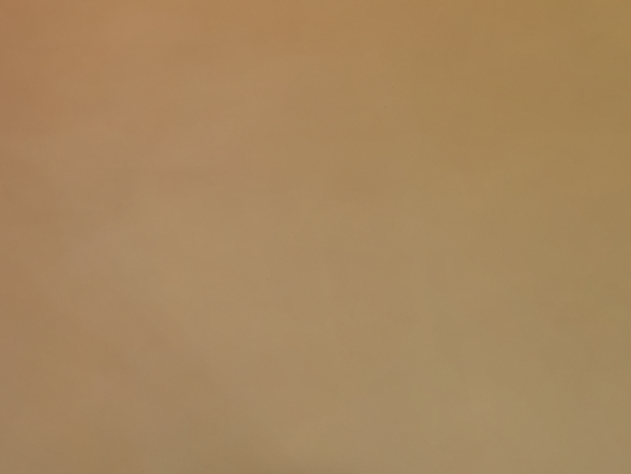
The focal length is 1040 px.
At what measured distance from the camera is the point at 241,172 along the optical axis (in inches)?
9.22

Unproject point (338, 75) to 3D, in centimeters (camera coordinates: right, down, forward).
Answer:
(0.5, -3.7, 24.0)

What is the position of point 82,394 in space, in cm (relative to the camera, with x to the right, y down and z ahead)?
(-5.0, 3.4, 22.2)

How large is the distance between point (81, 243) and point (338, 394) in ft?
0.217

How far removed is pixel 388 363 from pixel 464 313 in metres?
0.020

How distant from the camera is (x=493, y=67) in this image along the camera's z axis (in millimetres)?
240

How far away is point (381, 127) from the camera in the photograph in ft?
0.776

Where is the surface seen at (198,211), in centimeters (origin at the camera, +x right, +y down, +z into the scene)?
(-2.6, -0.6, 23.2)

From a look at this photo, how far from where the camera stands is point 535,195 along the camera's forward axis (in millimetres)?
232

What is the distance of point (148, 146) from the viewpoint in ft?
0.775

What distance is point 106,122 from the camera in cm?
23.8

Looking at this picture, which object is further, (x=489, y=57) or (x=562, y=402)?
(x=489, y=57)

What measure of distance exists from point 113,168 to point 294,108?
4.3cm

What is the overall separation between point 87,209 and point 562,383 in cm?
11.1

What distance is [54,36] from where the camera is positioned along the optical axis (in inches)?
9.59

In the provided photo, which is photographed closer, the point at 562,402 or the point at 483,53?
the point at 562,402

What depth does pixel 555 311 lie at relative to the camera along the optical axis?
225 mm

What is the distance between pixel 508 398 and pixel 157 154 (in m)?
0.095

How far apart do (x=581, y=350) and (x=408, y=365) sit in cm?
3.8

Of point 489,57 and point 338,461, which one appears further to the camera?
point 489,57

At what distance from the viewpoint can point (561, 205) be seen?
23.1cm
